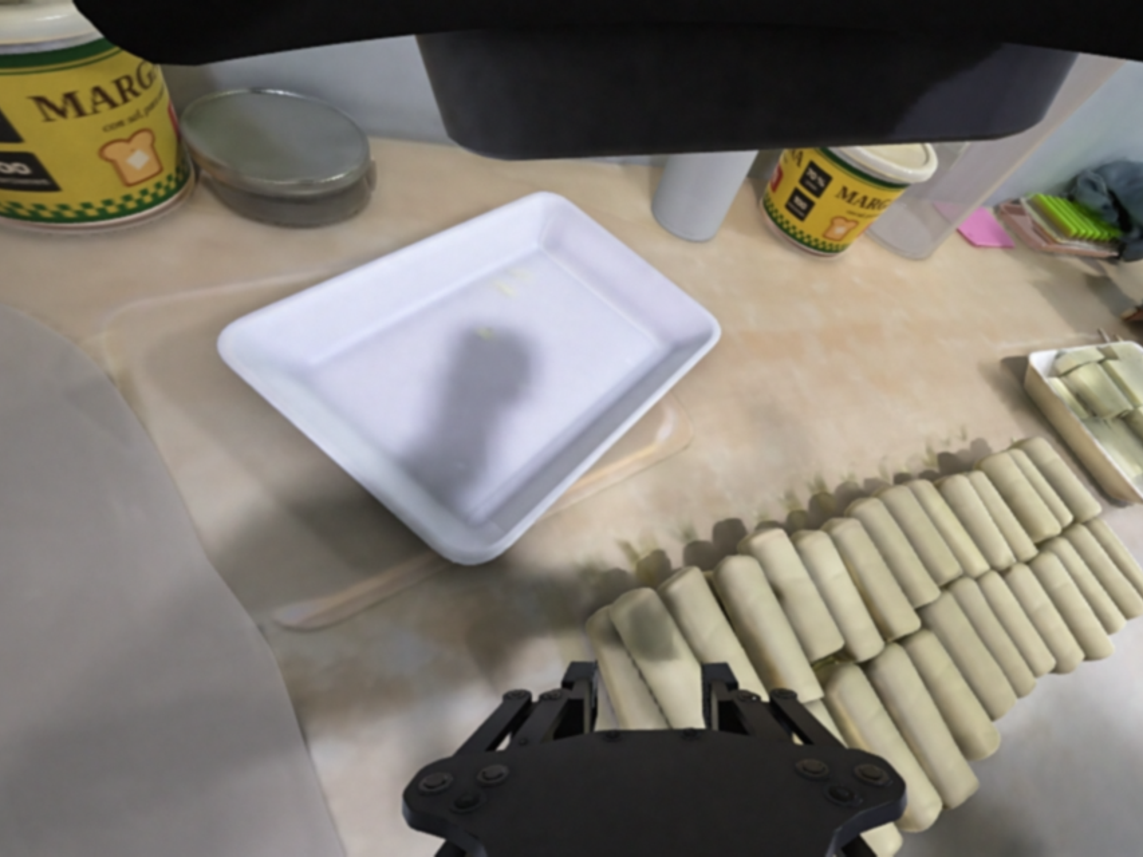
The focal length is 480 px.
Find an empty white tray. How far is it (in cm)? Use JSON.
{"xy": [513, 393], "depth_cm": 29.8}
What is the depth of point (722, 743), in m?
0.10
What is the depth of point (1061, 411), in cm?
45.7
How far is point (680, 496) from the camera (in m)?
0.30
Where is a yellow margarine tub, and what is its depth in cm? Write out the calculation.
Position in the image: (800, 204)
Opposite edges: (771, 178), (870, 223)
Size in the image = sqrt((870 - 771)^2 + (223 - 178)^2) = 109 px
Physical size ≈ 10.8 cm
Depth = focal length * physical size / size in the image = 480 * 10.8 / 109 = 47.6 cm
